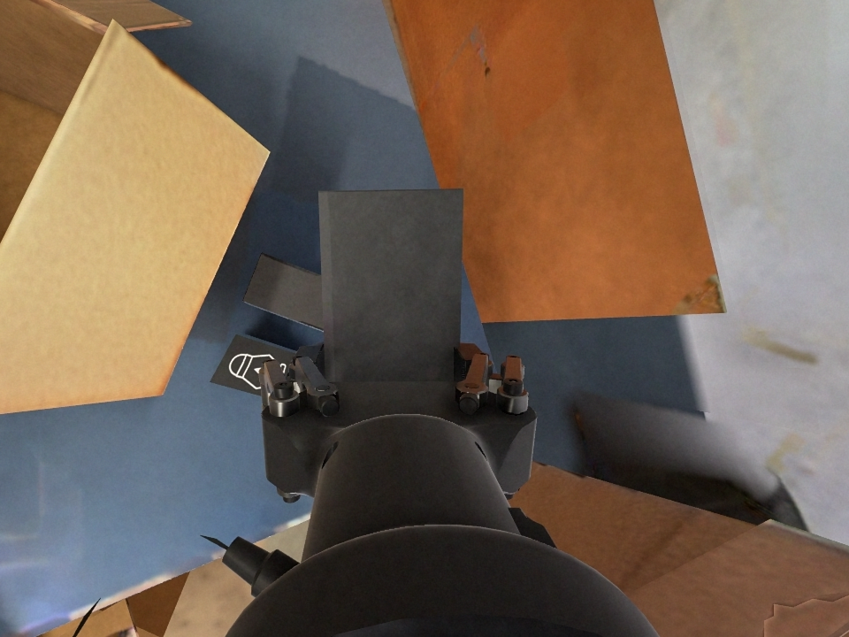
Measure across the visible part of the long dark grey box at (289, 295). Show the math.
Actual size ≈ 7.4 cm
Opposite edges: (282, 316), (301, 267)
Apparent size = √((301 − 282)² + (316 − 267)²) = 53 px
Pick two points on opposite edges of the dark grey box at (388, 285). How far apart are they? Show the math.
Actual size ≈ 7.3 cm
Opposite edges: (322, 286), (461, 284)
Apparent size = √((461 − 322)² + (286 − 284)²) = 139 px
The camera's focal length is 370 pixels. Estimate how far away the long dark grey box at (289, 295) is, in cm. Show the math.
Depth = focal length × actual size / apparent size = 370 × 7.4 / 53 = 51.7 cm
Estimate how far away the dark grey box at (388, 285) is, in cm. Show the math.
Depth = focal length × actual size / apparent size = 370 × 7.3 / 139 = 19.4 cm
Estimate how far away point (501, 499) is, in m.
0.08
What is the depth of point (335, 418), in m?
0.12
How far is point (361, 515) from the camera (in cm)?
6.6
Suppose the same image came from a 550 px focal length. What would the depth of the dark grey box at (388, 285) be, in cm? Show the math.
Depth = focal length × actual size / apparent size = 550 × 7.3 / 139 = 28.9 cm
